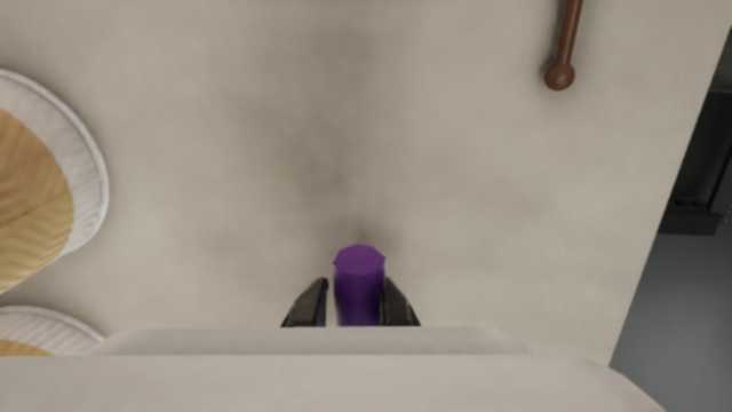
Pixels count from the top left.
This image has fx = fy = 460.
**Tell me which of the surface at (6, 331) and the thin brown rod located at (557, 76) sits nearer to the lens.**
The thin brown rod located at (557, 76).

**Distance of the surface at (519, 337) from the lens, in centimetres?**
Around 18.5 centimetres.

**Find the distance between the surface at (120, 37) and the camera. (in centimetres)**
Around 14.1 centimetres.

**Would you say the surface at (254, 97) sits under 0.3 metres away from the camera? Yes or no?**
Yes.

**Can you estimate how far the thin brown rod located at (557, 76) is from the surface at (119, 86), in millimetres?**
Around 136 millimetres.

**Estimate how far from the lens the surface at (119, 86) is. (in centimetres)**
Around 14.7 centimetres.

